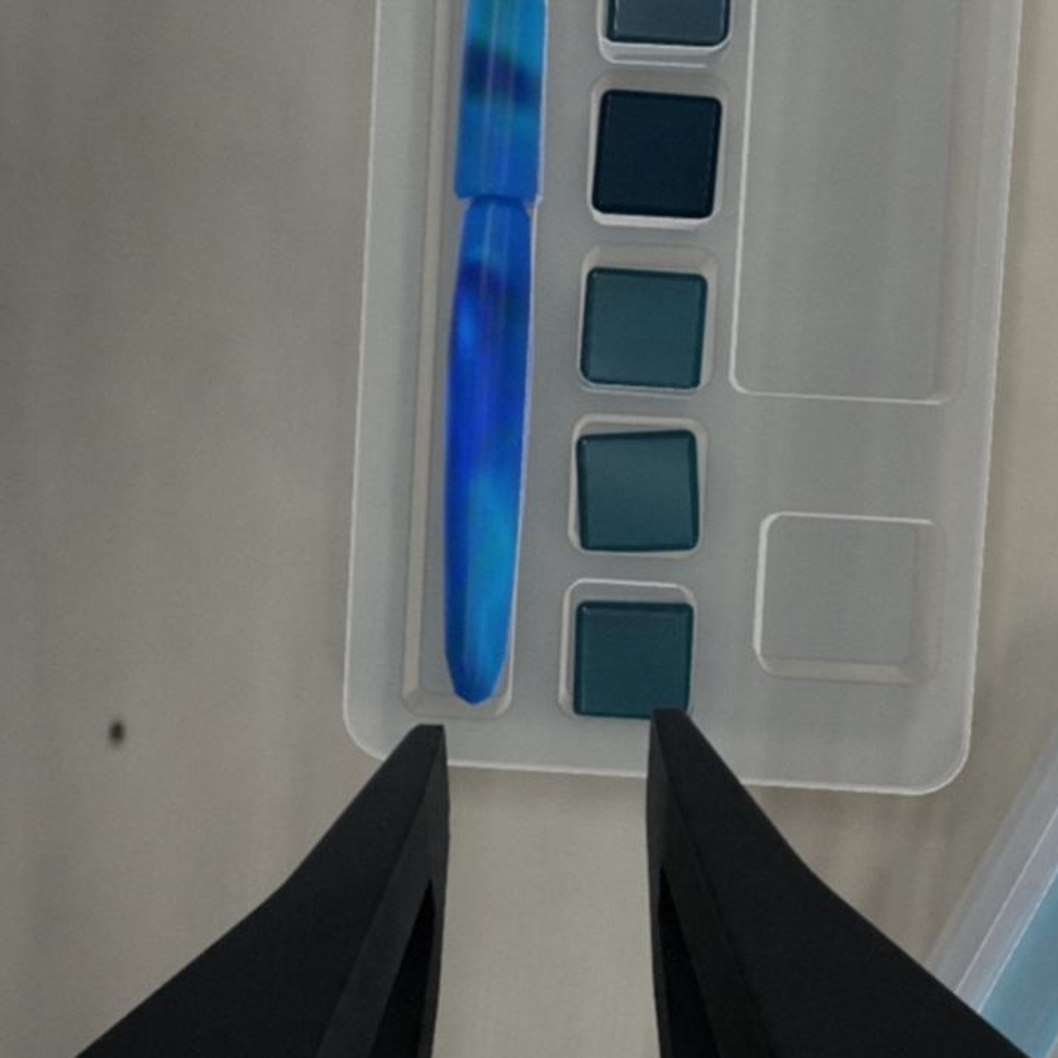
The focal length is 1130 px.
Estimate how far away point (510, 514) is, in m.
0.186
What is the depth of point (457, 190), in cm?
18.5
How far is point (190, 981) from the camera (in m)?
0.068
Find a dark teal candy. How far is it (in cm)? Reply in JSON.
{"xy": [642, 335], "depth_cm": 18.6}
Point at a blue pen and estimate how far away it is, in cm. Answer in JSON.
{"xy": [480, 363], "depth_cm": 18.2}
